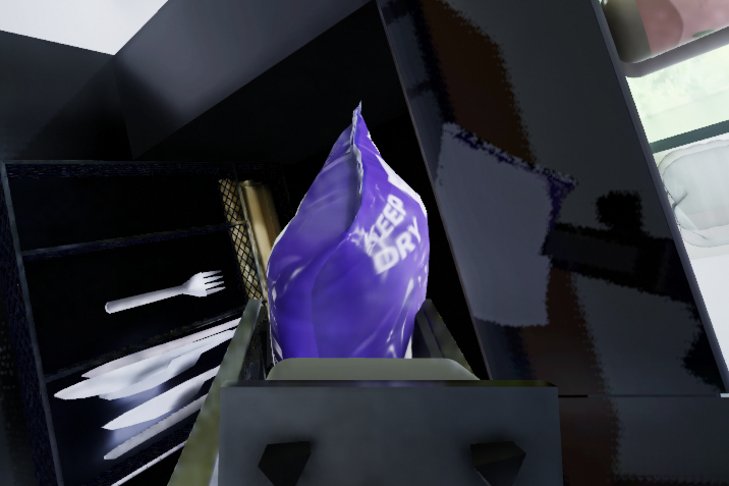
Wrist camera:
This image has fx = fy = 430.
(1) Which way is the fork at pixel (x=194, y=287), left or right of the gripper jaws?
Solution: left
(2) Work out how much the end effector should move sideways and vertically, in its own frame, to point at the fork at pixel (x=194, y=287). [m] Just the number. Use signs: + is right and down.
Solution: -0.141, 0.135
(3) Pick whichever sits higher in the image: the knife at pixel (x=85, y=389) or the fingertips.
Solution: the fingertips
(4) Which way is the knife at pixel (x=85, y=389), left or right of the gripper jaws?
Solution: left
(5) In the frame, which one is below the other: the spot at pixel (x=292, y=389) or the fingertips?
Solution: the spot at pixel (x=292, y=389)
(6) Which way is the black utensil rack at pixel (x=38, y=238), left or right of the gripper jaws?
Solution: left
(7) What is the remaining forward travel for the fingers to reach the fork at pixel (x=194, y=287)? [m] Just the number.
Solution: 0.285
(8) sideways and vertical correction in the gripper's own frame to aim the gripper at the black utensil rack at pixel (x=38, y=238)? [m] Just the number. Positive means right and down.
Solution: -0.241, 0.050
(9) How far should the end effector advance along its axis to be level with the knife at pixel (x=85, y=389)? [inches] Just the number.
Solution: 6.5
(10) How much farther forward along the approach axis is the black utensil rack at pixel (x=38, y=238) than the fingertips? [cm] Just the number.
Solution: 20.8
